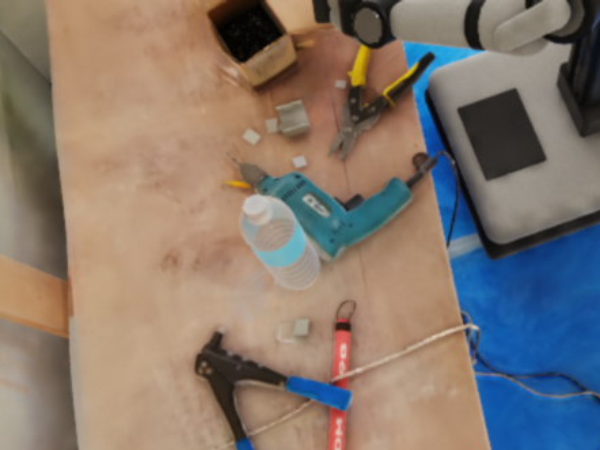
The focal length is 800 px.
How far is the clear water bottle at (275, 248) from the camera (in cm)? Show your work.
Actual size ≈ 7.1 cm
Opposite edges: (260, 259), (302, 230)
Size in the image = √((302 − 260)² + (259 − 230)²) = 51 px
Depth = focal length × actual size / size in the image = 800 × 7.1 / 51 = 111.4 cm
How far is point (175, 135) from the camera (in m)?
1.34
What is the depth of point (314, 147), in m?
1.32
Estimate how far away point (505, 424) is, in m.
1.89
